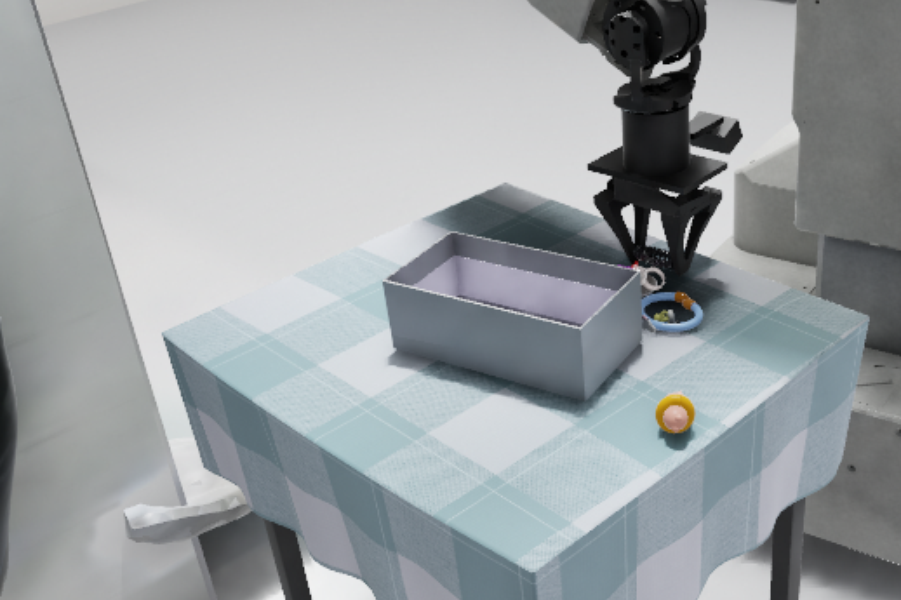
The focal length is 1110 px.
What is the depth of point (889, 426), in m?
1.136
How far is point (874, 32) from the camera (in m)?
1.061
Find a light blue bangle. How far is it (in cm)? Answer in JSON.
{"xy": [651, 322], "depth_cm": 92.5}
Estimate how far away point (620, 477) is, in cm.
76.3
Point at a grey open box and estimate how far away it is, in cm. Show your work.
Position in the image: (580, 308)
Edge pixels: (383, 287), (641, 342)
Size in the image = √((641 - 383)² + (342 - 287)²) = 264 px
True size ≈ 21.4 cm
Depth = focal length · true size / size in the image = 1110 · 21.4 / 264 = 90.0 cm
